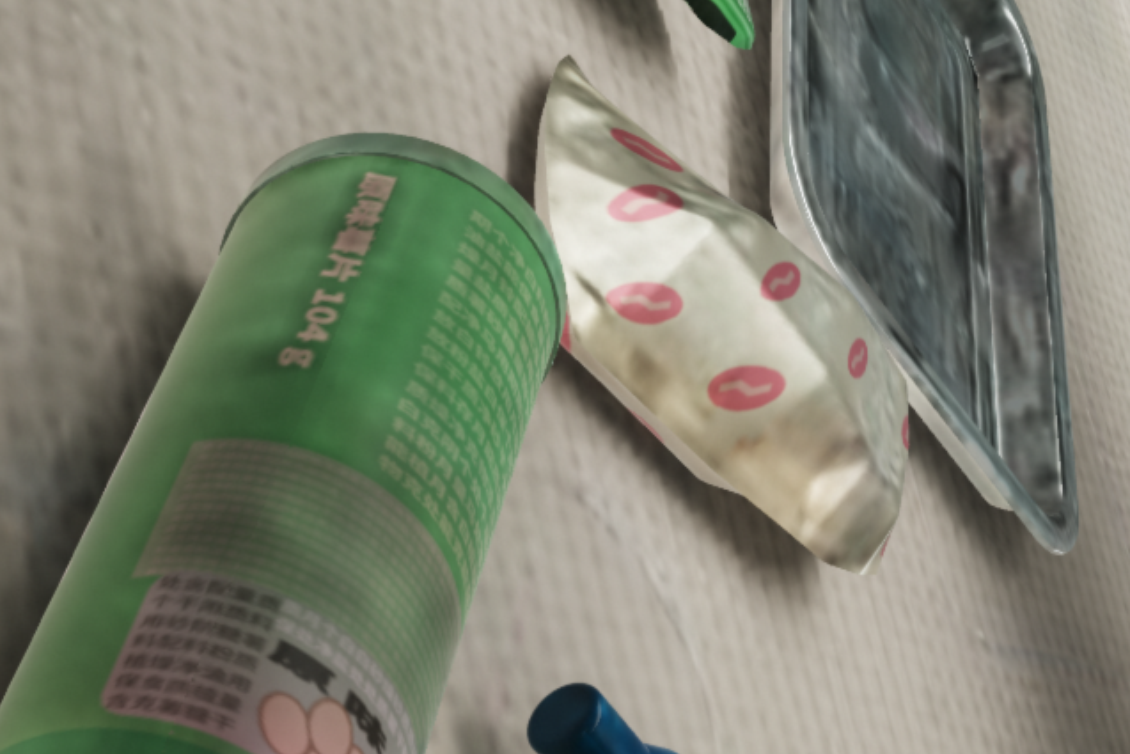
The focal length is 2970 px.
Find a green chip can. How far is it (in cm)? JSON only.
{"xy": [311, 392], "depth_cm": 47.7}
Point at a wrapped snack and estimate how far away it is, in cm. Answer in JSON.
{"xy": [683, 300], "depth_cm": 69.6}
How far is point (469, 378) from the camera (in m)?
0.500
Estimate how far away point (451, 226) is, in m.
0.522
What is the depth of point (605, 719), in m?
0.583
